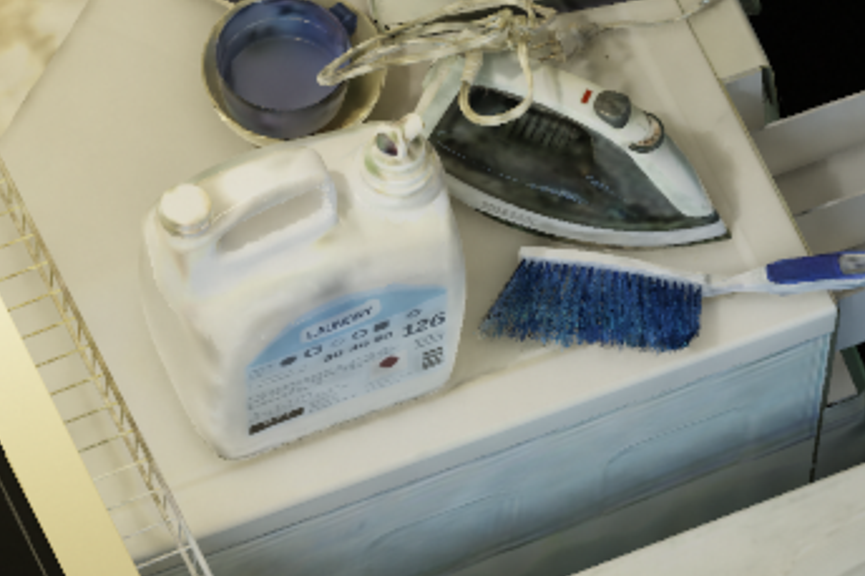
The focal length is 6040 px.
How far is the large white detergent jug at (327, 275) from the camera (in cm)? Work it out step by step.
Actual size ≈ 24.9 cm
Endpoints: (153, 339), (457, 229)
Apparent size = √((457 − 153)² + (339 − 229)²) = 323 px
Depth = focal length × actual size ÷ apparent size = 6040 × 24.9 ÷ 323 = 465.6 cm
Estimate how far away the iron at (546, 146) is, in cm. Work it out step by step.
Actual size ≈ 26.9 cm
Endpoints: (401, 25), (669, 248)
Apparent size = √((669 − 401)² + (248 − 25)²) = 349 px
Depth = focal length × actual size ÷ apparent size = 6040 × 26.9 ÷ 349 = 465.5 cm
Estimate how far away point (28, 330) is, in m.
4.62
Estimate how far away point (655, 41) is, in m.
4.75
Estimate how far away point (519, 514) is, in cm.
470.5
